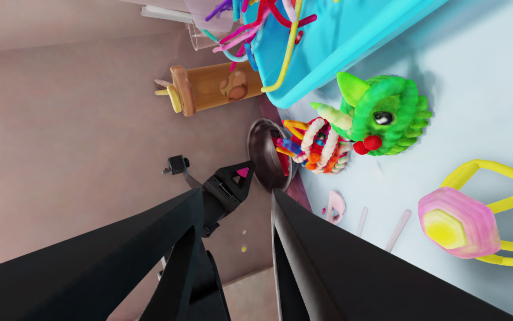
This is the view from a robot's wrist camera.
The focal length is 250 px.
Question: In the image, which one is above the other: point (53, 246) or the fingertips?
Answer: The fingertips

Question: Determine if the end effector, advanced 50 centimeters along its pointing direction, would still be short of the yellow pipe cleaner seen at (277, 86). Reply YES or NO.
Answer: NO

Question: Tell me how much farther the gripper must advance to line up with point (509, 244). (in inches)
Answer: Approximately 1.4 inches

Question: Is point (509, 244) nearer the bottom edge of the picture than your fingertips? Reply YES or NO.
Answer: YES

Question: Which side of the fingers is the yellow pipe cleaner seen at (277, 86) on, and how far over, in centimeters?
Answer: Right 3.3 centimeters

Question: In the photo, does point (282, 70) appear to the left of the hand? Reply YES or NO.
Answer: NO

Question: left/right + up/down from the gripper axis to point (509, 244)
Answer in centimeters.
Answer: Right 16.3 centimeters and down 5.6 centimeters

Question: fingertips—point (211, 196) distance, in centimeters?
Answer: Approximately 31.7 centimeters

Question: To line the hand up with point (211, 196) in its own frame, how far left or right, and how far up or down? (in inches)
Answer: Left 2.6 inches and down 6.8 inches

